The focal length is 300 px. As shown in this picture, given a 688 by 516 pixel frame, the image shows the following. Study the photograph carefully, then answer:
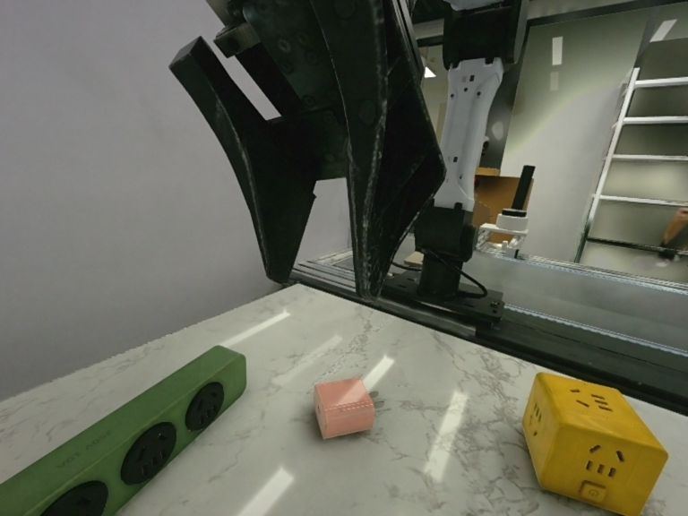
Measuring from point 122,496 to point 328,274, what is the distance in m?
0.456

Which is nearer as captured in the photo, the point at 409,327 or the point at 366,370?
the point at 366,370

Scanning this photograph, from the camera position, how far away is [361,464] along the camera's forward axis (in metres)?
0.223

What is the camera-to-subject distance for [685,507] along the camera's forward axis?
8.22 inches

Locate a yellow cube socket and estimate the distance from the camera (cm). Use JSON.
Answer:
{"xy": [579, 431], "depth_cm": 19.6}

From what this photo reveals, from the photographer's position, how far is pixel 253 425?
24.9cm

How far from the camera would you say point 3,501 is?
0.144 metres

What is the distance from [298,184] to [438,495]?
0.231 m

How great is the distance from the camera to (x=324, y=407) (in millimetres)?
238

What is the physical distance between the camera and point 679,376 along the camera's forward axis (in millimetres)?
353

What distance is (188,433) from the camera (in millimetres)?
225

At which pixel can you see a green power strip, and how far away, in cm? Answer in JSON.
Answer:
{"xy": [203, 382], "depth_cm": 23.1}

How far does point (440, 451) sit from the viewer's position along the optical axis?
238 mm

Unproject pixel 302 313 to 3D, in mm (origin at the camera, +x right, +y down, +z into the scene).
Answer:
(-63, 83, 447)

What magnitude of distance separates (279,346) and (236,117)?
0.913 feet

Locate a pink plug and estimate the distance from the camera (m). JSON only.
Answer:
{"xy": [356, 406], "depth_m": 0.243}

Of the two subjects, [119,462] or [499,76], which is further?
[499,76]

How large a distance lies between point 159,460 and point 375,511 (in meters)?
0.149

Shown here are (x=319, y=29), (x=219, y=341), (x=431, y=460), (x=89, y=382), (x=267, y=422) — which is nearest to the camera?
(x=319, y=29)

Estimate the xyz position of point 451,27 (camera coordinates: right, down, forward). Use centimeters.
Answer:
(14.1, -30.4, 39.1)
